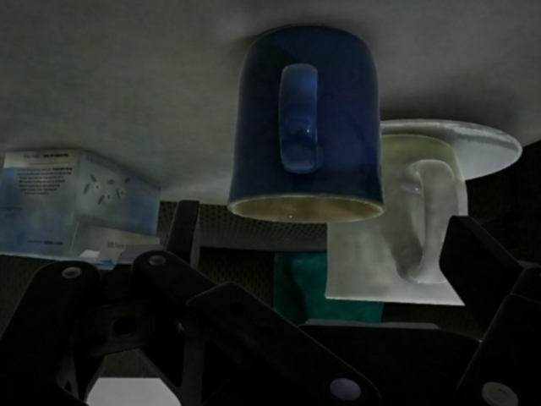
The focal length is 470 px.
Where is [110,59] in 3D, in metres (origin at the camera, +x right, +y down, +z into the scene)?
(-0.072, -0.065, 0.210)

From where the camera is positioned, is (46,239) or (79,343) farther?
(46,239)

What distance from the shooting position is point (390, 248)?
0.251 meters

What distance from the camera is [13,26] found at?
0.186 meters

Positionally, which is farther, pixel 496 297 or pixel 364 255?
pixel 364 255

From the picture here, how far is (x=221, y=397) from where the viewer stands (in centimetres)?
7.9

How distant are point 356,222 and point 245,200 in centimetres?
11.5

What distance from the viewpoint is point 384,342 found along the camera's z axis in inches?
3.74

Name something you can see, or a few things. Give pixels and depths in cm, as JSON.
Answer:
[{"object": "blue mug", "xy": [329, 165], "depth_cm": 15.9}]

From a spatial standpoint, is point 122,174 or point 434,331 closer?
point 434,331

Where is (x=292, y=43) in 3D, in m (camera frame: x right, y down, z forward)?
(0.008, -0.058, 0.170)

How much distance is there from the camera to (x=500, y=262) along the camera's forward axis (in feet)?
0.429

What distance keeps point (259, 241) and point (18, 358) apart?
801 millimetres

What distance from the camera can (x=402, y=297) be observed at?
9.61 inches

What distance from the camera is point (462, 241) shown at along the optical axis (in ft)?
0.499

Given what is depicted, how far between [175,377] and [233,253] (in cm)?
100.7

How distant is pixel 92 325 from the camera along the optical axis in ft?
0.347

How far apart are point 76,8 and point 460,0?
137 mm
